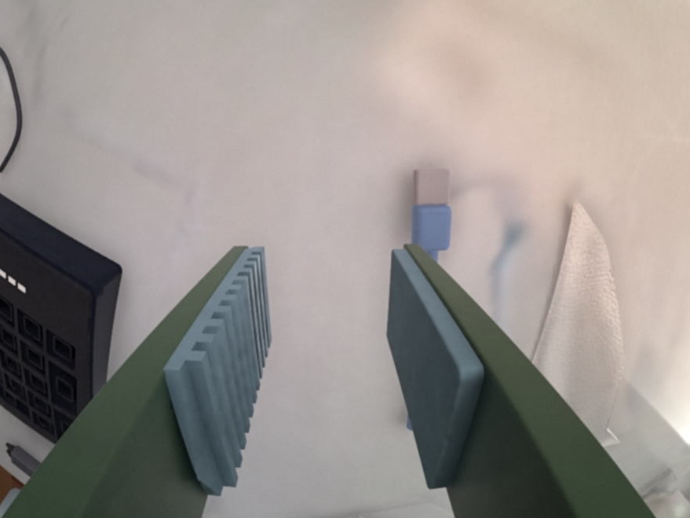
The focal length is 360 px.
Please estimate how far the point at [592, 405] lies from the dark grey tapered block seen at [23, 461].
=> 37.4 centimetres
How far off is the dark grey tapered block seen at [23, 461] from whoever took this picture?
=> 15.4 centimetres
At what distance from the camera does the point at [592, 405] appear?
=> 14.3 centimetres
